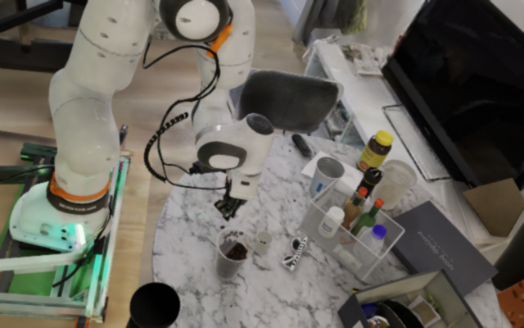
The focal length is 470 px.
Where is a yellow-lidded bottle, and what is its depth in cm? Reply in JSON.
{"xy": [374, 160], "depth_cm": 161.2}
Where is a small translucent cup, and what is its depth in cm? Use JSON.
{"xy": [264, 240], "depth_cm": 134.6}
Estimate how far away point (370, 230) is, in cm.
132.6
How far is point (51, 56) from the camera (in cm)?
217.9
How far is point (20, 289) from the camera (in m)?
1.023
